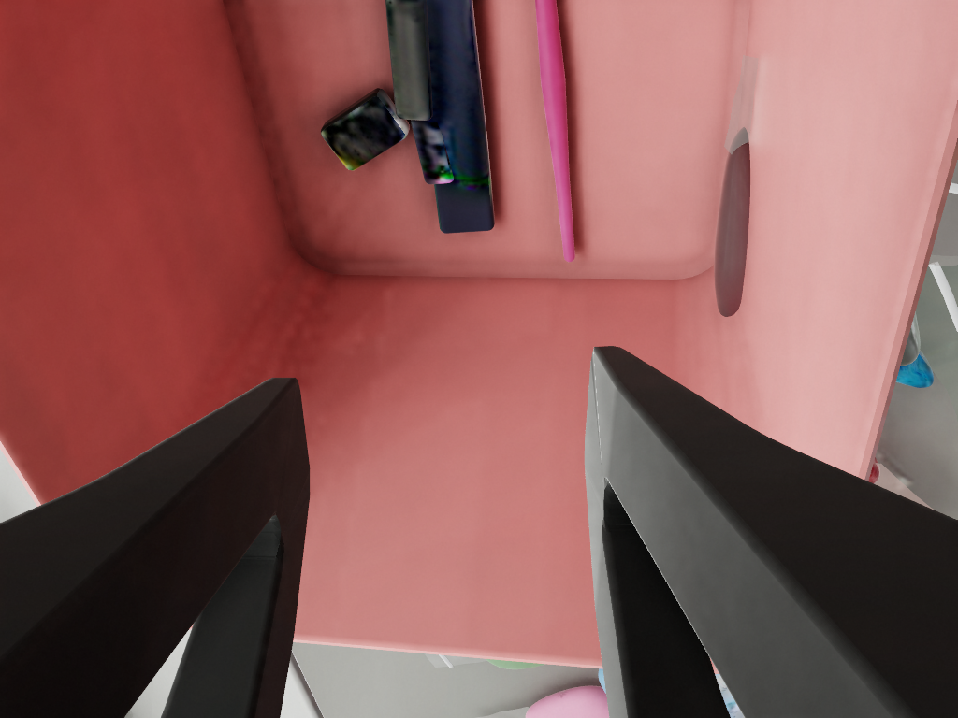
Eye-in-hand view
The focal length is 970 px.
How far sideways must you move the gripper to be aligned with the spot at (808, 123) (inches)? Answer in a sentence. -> The TCP must translate sideways to align with the spot at (808, 123), by 2.2 inches right.
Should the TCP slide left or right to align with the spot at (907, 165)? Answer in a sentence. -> The side of the gripper that the spot at (907, 165) is on is the right.
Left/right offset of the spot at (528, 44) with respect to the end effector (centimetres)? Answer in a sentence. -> Seen from the wrist camera, the spot at (528, 44) is offset from the fingertips by 1.4 centimetres right.
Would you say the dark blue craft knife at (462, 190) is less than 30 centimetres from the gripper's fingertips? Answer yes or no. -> Yes
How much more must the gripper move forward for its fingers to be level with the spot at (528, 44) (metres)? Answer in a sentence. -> The forward offset of the spot at (528, 44) from the gripper's fingertips along the tool axis is 0.138 metres.
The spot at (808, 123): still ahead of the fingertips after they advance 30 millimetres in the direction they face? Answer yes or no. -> Yes
